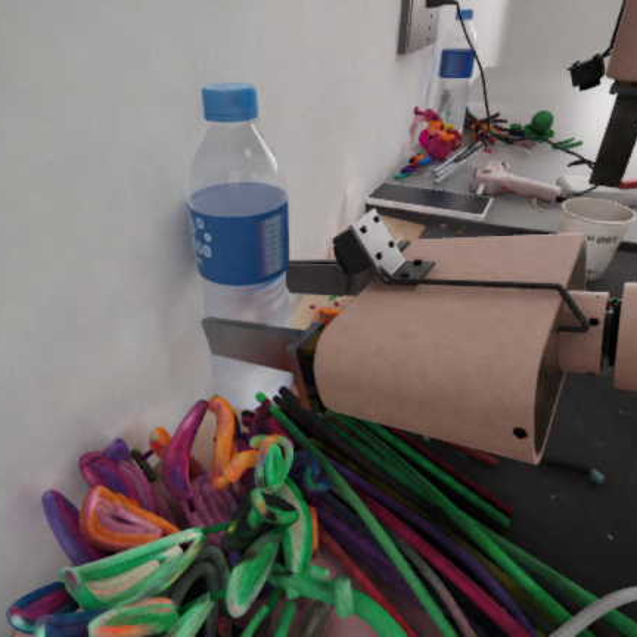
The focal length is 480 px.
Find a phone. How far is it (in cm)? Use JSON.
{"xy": [410, 195], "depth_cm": 67.9}
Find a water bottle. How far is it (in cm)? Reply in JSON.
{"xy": [241, 282], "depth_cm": 29.7}
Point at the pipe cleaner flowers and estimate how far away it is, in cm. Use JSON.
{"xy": [92, 587], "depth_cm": 20.2}
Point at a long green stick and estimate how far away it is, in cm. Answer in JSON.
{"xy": [357, 503], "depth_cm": 25.2}
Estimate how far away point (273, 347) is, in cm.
26.6
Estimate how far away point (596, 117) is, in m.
1.119
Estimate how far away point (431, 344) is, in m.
0.194
